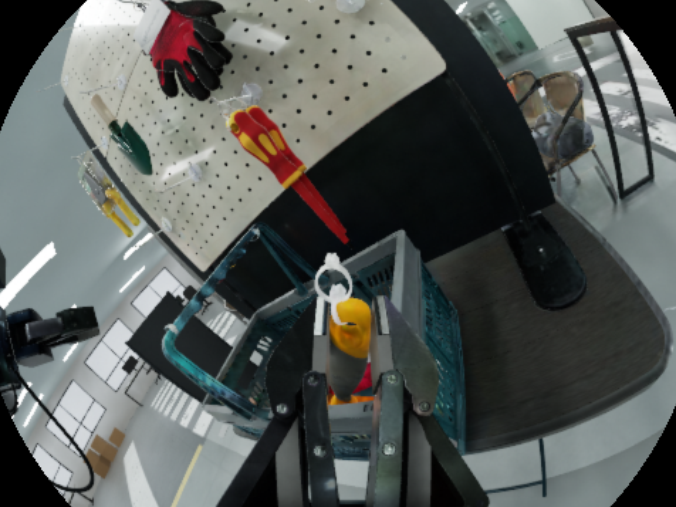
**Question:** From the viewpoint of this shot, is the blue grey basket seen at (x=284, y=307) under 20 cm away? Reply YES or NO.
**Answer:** NO.

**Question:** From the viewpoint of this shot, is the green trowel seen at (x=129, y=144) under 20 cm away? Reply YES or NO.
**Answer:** NO.

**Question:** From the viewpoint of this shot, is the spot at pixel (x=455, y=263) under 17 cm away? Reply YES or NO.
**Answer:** NO.

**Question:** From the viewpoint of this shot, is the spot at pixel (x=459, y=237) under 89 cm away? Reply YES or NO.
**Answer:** YES.

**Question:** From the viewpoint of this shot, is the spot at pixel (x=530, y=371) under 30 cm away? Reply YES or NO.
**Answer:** YES.

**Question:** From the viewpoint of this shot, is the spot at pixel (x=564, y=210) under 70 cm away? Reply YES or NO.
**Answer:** YES.

